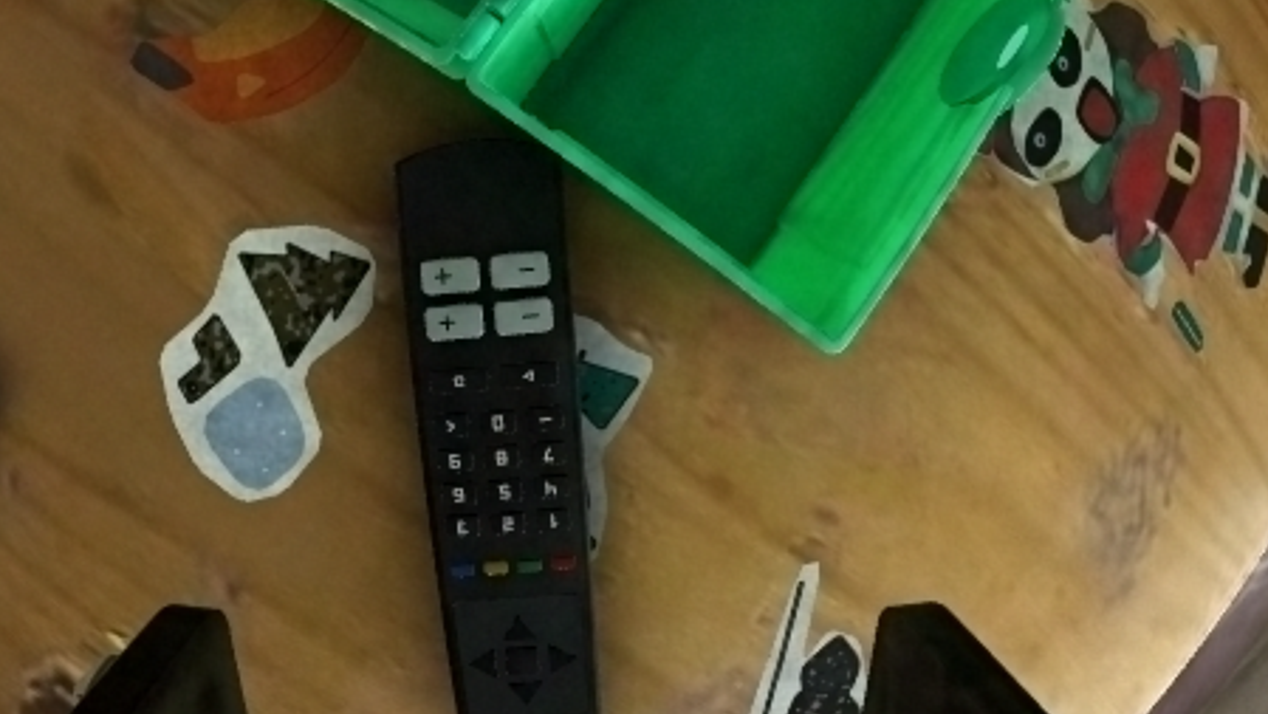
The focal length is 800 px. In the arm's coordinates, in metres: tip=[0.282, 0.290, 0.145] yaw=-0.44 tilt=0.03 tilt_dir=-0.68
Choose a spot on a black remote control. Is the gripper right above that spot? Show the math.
Black remote control: at (501, 402)
Where the gripper would land: (539, 422)
Offset right in the picture: about -0.008 m
Offset up in the picture: about 0.004 m
Picture right, in the arm's axes = (cos(yaw), sin(yaw)) = (cos(-0.44), sin(-0.44)) = (0.905, -0.426)
Picture up, in the arm's axes = (-sin(yaw), cos(yaw)) = (0.426, 0.905)
Move = offset right * picture right + offset up * picture up = -0.008 * (0.905, -0.426) + 0.004 * (0.426, 0.905) = (-0.006, 0.007) m
New position = tip + move = (0.282, 0.290) + (-0.006, 0.007) = (0.276, 0.297) m
Distance to move = sqrt((-0.006)^2 + 0.007^2) = 0.009 m
Lined up (within 0.02 m)? 0.009 < 0.02, so yes
